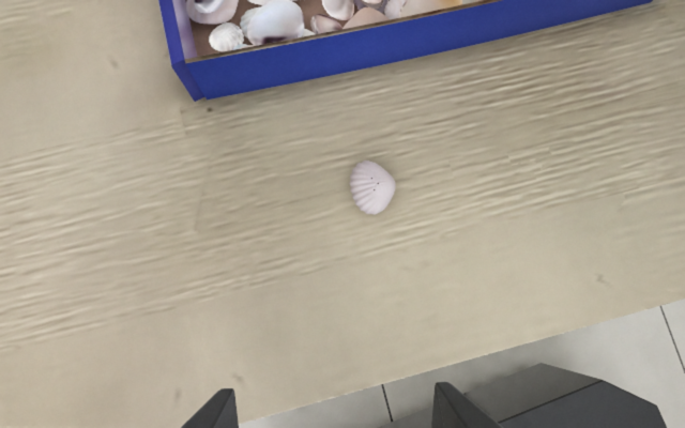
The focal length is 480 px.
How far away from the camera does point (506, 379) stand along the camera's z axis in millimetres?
889

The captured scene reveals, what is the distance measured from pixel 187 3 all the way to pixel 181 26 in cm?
3.1

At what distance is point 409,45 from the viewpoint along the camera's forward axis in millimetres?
245

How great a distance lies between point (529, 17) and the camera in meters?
0.25

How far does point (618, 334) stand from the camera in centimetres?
97.0

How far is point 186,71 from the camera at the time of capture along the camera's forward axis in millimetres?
223

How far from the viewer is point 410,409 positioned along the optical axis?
3.051ft

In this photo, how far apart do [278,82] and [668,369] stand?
1.06 meters

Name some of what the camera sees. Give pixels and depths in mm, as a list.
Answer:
- white cockle (221, 39): 253 mm
- cardboard box (347, 55): 239 mm
- small pink seashell (375, 195): 240 mm

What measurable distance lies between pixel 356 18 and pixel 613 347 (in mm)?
973

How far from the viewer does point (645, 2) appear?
0.27m

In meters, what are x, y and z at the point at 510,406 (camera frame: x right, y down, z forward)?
(0.262, 0.301, 0.744)

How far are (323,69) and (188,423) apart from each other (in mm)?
199

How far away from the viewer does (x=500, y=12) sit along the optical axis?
0.771ft

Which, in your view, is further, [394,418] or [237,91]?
[394,418]

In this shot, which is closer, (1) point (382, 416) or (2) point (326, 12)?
(2) point (326, 12)

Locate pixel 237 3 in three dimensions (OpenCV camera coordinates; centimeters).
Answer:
(-5.7, -11.3, 25.5)
